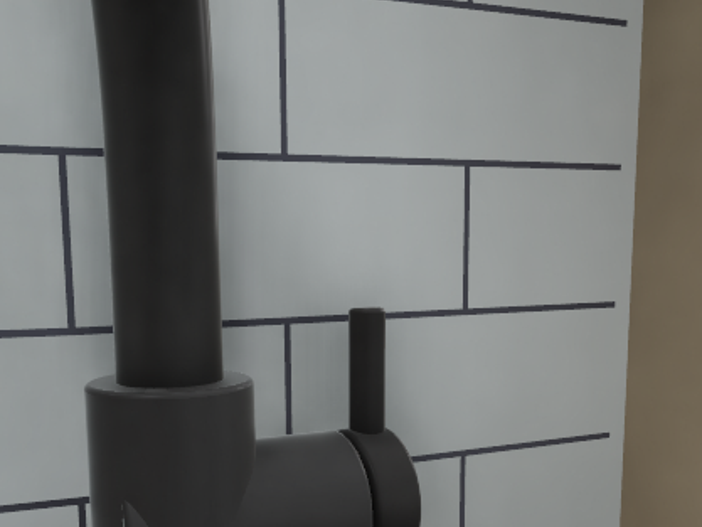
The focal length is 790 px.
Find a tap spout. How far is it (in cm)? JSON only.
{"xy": [152, 59], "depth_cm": 13.1}
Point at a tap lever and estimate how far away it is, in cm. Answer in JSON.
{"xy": [399, 521], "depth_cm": 15.6}
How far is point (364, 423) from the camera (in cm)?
16.3
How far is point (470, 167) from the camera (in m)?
0.20
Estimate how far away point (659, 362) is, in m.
0.21
